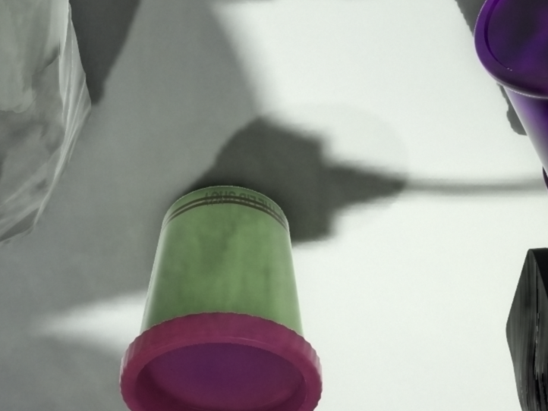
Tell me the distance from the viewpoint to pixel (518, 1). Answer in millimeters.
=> The camera is 195 millimeters from pixel (518, 1).
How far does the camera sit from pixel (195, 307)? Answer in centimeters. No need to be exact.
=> Close to 22 centimeters.
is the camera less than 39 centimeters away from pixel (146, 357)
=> yep
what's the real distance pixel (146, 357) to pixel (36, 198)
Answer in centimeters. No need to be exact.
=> Around 5 centimeters.
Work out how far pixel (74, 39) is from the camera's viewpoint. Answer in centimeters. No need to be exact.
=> 20 centimeters.
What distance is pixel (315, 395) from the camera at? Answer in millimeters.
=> 226 millimeters or so.
